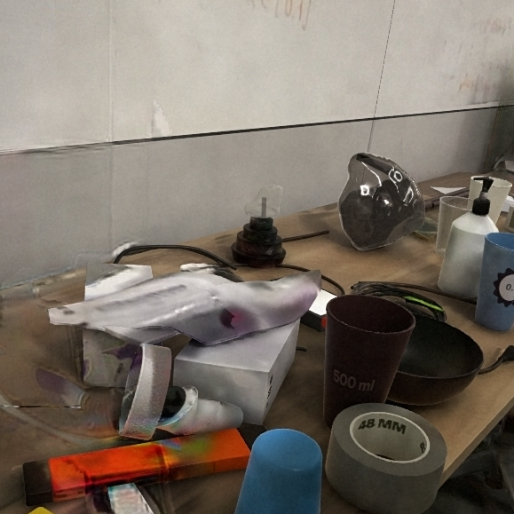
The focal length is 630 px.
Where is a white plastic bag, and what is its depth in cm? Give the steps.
Position in the image: (213, 304)
Edge pixels: (47, 309), (310, 306)
Span in pixels = sqrt((310 - 47)**2 + (309 - 306)**2) = 263 px
True span ~ 30.7 cm
Distance from the camera = focal length * true span / span in pixels = 630 * 30.7 / 263 = 73.5 cm
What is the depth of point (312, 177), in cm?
142.9
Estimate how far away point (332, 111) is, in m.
1.396
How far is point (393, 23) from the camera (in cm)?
146.1
